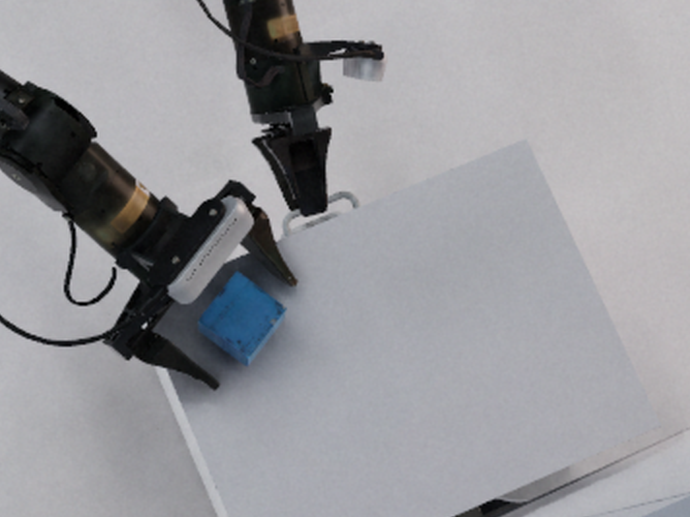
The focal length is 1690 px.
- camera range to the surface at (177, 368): 1.31 metres
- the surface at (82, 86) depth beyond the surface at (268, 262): 0.40 metres
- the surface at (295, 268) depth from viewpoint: 1.38 metres
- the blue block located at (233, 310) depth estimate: 1.32 metres
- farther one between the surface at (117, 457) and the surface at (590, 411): The surface at (117, 457)
